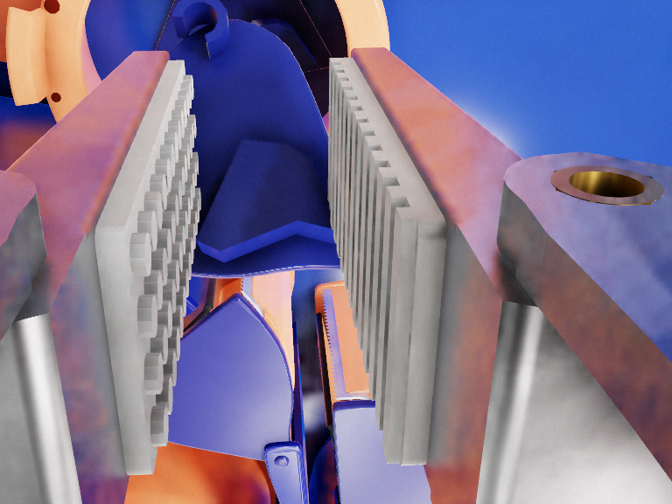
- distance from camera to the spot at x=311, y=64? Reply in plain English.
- That's 7.8 inches.
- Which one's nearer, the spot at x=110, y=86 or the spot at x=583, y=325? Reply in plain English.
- Looks like the spot at x=583, y=325.
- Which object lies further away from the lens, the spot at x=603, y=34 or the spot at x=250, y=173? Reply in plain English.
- I'd go with the spot at x=603, y=34.
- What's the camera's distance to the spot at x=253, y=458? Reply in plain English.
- Roughly 7.5 inches from the viewpoint.
